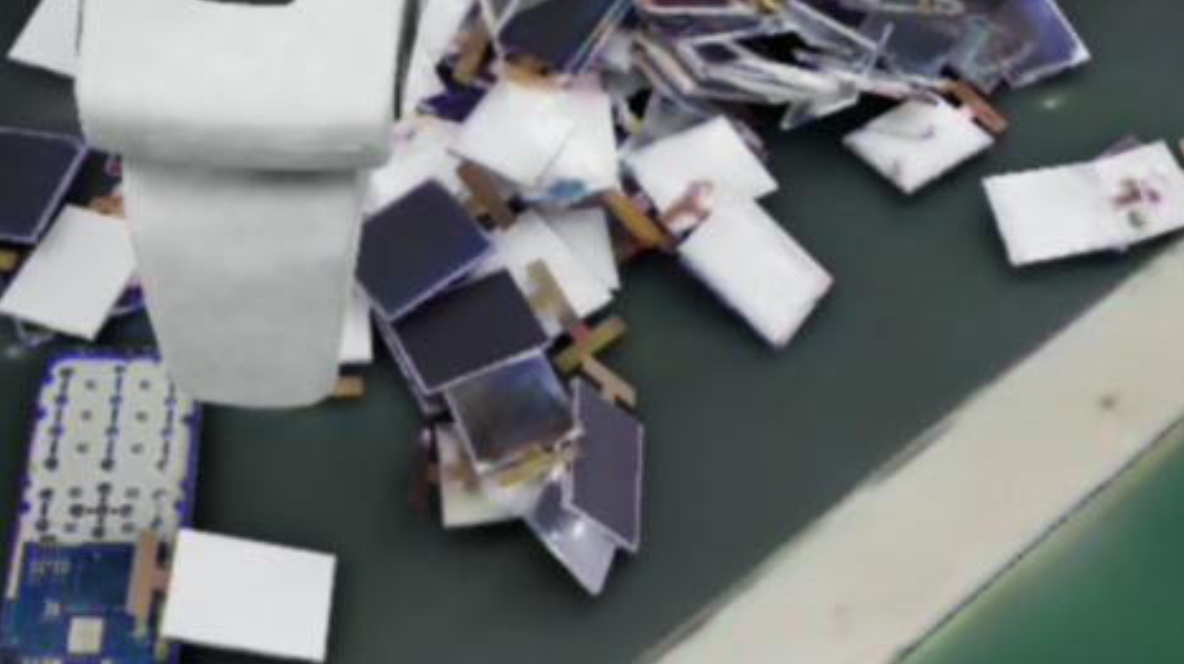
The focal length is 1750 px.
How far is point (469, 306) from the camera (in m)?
0.572
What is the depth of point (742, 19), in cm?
65.0
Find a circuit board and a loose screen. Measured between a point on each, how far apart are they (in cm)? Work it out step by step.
Circuit board: pixel (72, 558), depth ≈ 50.3 cm
Loose screen: pixel (429, 260), depth ≈ 56.8 cm
Gap across the image ≈ 12.8 cm
Depth gap = 56.8 − 50.3 = 6.5 cm
Straight-line distance = √(gap across the image² + depth gap²) = √(12.8² + 6.5²) = 14.4 cm
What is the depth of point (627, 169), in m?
0.595
